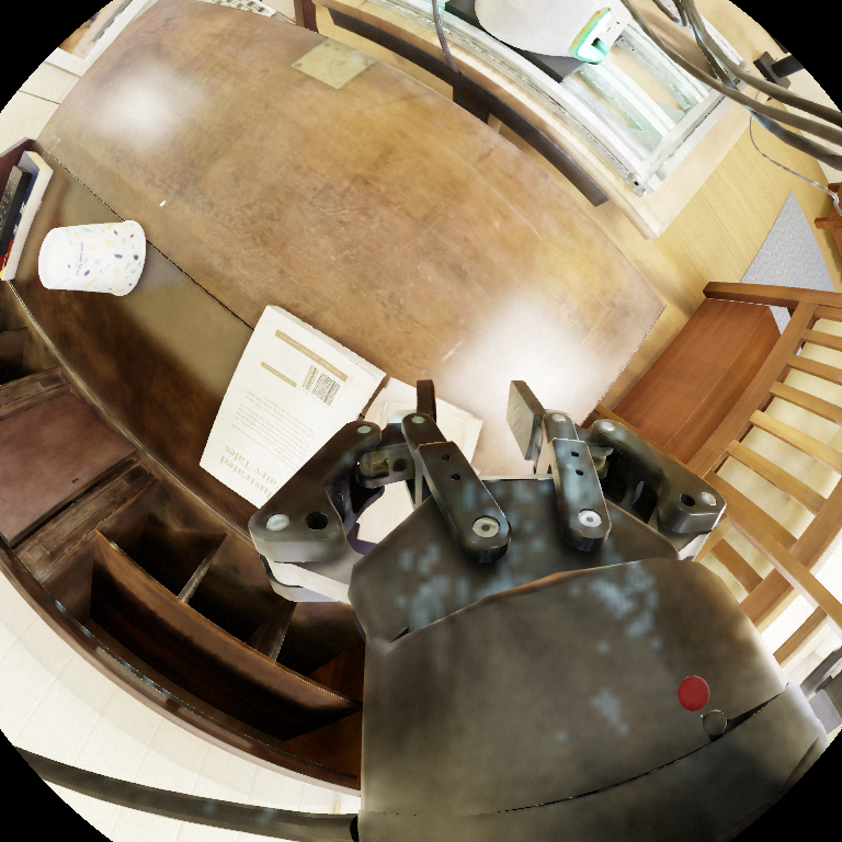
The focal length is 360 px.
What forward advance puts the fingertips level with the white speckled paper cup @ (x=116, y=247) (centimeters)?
15.7 centimeters
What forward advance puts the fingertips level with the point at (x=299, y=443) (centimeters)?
13.1 centimeters
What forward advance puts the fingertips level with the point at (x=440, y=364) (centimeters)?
17.6 centimeters
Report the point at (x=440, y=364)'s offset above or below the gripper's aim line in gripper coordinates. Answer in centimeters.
4.4 centimeters down
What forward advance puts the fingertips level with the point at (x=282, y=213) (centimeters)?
21.2 centimeters
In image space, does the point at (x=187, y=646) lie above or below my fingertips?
below
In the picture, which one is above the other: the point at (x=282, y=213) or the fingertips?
the point at (x=282, y=213)
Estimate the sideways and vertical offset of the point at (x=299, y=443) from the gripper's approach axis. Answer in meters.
0.137 meters left, then 0.106 meters down
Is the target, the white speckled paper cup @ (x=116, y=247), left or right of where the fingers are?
left
